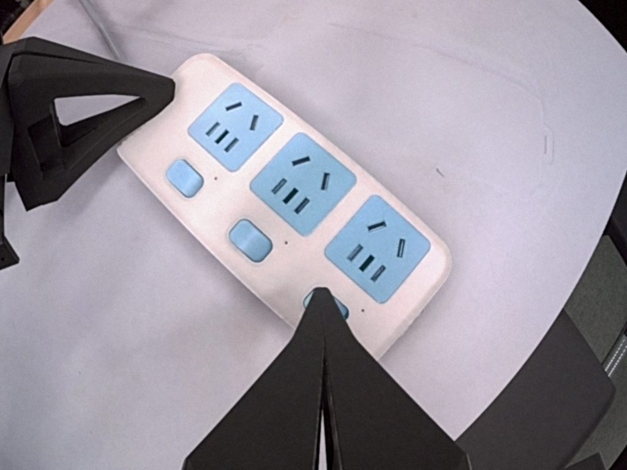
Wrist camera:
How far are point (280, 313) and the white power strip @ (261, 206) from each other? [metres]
0.04
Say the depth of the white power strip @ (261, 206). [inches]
5
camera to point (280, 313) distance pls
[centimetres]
13
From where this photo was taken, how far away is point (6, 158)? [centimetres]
6
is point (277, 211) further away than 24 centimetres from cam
no
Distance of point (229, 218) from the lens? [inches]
5
